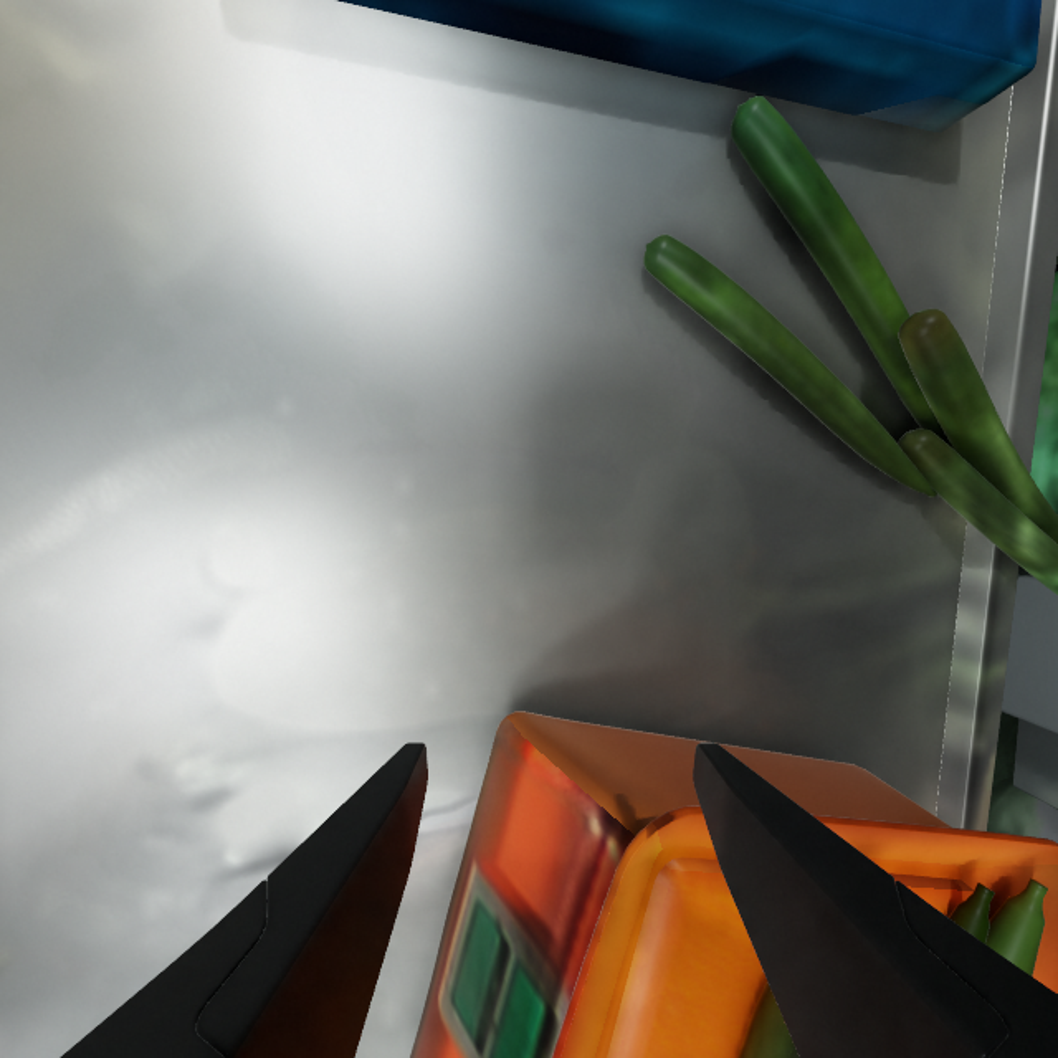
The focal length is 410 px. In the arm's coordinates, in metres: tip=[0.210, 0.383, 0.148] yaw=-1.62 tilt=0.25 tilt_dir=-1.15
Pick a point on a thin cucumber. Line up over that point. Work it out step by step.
Thin cucumber: at (829, 232)
Where the gripper would land: (484, 591)
Offset right in the image ≈ 0.193 m
Offset up in the image ≈ 0.198 m
Image right, in the arm's axes = (cos(yaw), sin(yaw)) = (cos(-1.62), sin(-1.62)) = (-0.049, -0.999)
Image up, in the arm's axes = (-sin(yaw), cos(yaw)) = (0.999, -0.049)
Move = offset right × image right + offset up × image up = 0.193 × (-0.049, -0.999) + 0.198 × (0.999, -0.049) = (0.188, -0.203) m
New position = tip + move = (0.210, 0.383) + (0.188, -0.203) = (0.398, 0.180) m
Distance to move = √(0.188² + (-0.203)²) = 0.277 m
Lined up already (within 0.02 m)? 0.277 ≥ 0.02, so no
